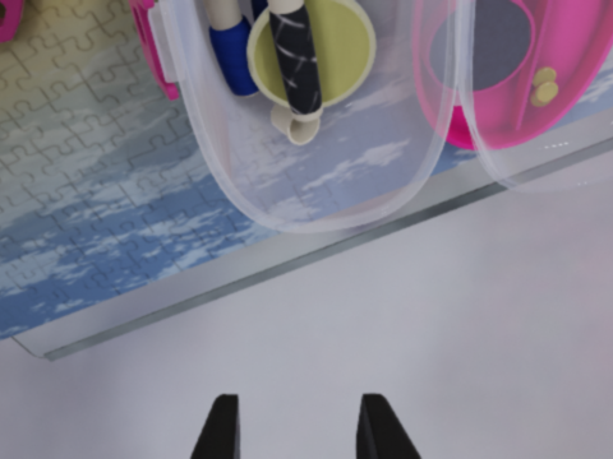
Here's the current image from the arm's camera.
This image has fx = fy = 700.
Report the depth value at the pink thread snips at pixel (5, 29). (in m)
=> 0.242 meters
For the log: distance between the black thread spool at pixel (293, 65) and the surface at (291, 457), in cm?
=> 15.7 centimeters
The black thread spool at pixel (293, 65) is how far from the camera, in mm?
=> 241 millimeters
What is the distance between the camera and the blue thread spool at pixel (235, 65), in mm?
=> 254 millimeters
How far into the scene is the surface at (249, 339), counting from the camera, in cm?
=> 33.9 centimeters
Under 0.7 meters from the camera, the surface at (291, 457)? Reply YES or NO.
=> YES
